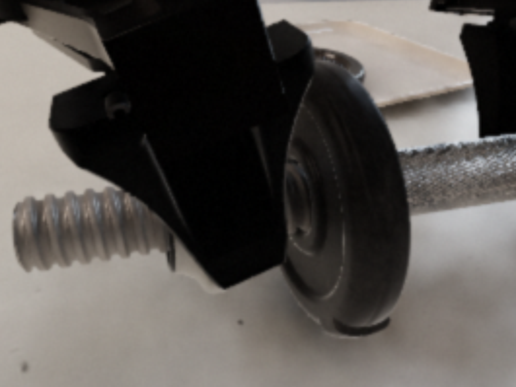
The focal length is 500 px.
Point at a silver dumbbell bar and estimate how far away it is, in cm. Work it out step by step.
Position in the image: (115, 224)
Opposite edges: (83, 192), (93, 258)
Apparent size = √((93 - 83)² + (258 - 192)²) = 67 px
True size ≈ 2.1 cm
Distance from the camera = focal length × true size / apparent size = 500 × 2.1 / 67 = 15.7 cm
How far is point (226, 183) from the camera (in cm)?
12.7
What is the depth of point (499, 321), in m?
0.186
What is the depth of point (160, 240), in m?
0.158
